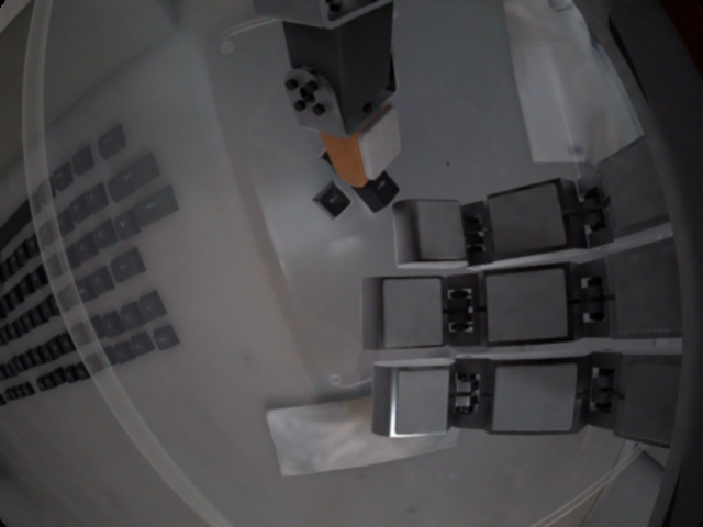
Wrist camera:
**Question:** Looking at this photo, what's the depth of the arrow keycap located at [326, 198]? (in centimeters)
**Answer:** 16.0

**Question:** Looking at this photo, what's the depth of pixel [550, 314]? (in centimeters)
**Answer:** 9.4

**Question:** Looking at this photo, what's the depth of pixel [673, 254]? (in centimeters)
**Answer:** 5.2

